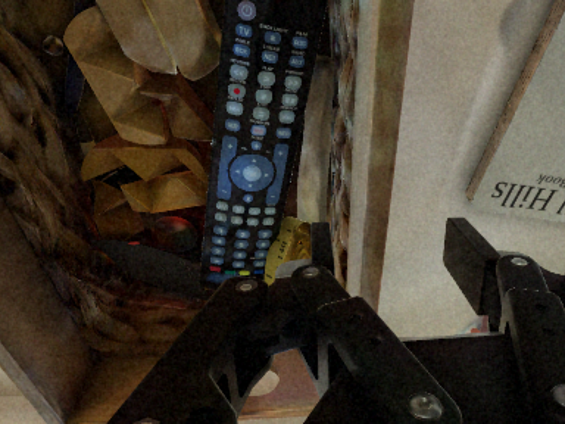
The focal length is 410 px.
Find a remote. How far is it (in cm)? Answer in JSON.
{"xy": [264, 53], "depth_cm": 20.4}
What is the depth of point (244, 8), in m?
0.19
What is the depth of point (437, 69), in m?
0.25
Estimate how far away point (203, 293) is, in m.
0.31
